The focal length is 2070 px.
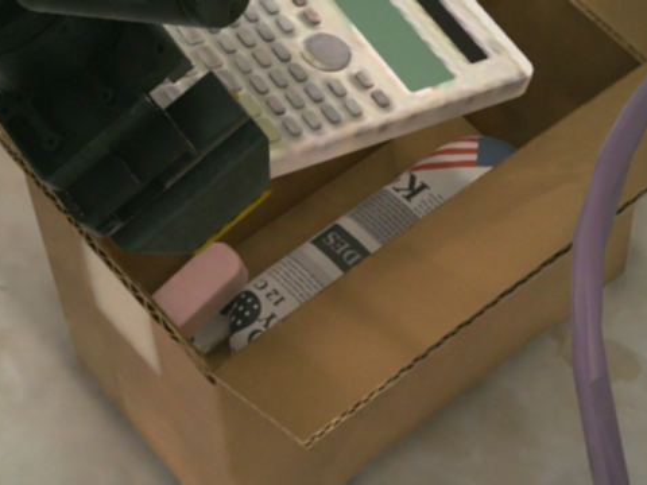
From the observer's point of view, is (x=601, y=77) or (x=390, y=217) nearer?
(x=601, y=77)

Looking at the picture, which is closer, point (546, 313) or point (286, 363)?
point (286, 363)

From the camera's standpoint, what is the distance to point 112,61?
654mm

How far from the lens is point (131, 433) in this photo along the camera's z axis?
3.124 ft

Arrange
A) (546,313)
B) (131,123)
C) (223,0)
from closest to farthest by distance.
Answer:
(223,0) → (131,123) → (546,313)

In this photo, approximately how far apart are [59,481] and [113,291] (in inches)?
5.79

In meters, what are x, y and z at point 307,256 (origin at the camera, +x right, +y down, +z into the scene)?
(-0.007, 0.006, 0.949)

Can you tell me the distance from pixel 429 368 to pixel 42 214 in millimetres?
182

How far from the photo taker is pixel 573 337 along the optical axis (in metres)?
0.377

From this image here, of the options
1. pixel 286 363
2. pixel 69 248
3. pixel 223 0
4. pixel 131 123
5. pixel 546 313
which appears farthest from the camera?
pixel 546 313

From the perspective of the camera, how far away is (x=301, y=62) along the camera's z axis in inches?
30.65

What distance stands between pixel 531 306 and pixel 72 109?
1.110 feet

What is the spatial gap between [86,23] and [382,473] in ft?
1.174

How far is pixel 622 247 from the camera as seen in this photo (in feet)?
3.147

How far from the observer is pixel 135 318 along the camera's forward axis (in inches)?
32.48

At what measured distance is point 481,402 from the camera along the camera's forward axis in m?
0.952

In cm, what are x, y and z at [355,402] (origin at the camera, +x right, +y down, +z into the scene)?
(1.1, 5.7, 73.6)

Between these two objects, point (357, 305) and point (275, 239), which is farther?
point (275, 239)

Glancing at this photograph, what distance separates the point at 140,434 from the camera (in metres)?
0.948

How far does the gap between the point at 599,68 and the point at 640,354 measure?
0.491ft

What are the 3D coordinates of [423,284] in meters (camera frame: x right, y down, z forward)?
(0.038, 0.016, 0.776)

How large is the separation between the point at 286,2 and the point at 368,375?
15.3 centimetres

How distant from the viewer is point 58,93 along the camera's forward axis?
2.152ft
